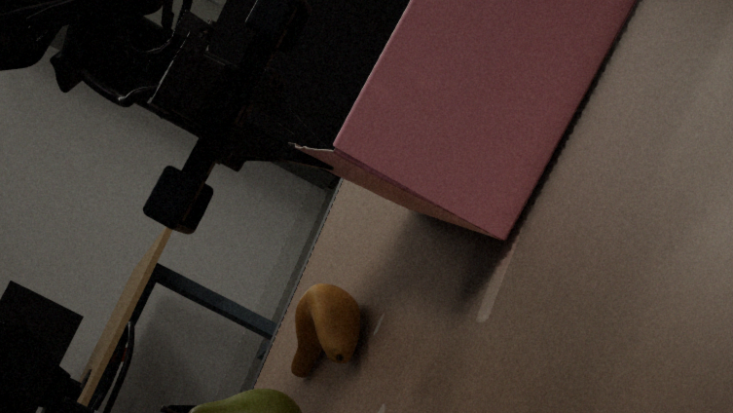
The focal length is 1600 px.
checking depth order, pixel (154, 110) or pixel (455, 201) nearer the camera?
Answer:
Pixel (455, 201).
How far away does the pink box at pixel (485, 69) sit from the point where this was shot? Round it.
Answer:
Around 93 cm.
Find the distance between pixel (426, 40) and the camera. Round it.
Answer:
Around 92 cm.
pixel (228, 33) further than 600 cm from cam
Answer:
No.
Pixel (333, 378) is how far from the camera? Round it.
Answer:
Around 122 cm.
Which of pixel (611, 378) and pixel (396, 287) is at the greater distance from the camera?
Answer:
Pixel (396, 287).
